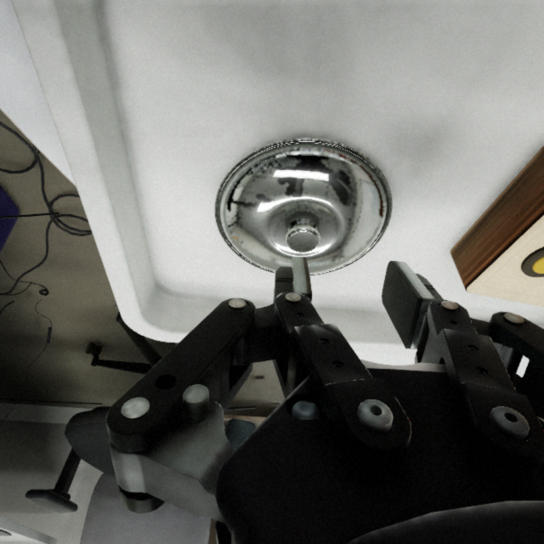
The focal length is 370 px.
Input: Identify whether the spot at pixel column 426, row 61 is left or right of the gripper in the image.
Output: Right.
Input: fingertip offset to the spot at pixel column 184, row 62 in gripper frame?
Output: Left 67mm / up 87mm / forward 14mm.
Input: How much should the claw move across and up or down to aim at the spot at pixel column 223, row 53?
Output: Left 52mm / up 90mm.
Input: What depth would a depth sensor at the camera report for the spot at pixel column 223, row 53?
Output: 143mm.
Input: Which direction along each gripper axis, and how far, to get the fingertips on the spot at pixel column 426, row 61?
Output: Right 26mm / up 87mm / forward 12mm.
